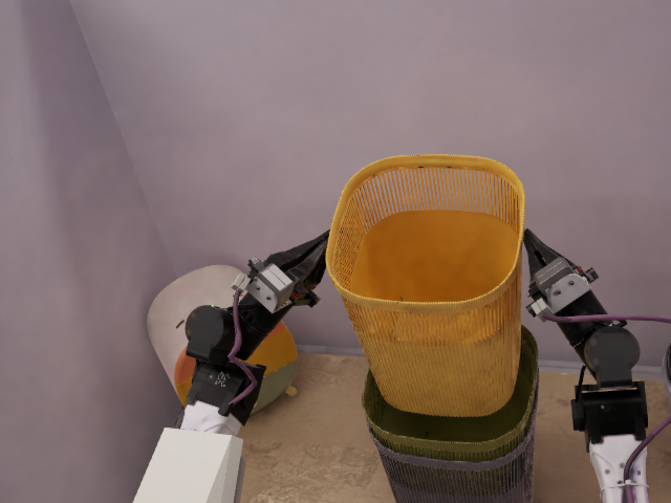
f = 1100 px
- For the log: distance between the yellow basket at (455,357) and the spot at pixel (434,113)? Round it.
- 0.5m
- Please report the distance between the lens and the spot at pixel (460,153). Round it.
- 1.8m
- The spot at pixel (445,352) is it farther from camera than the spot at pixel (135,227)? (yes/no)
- no
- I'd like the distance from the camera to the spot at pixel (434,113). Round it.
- 1.7m
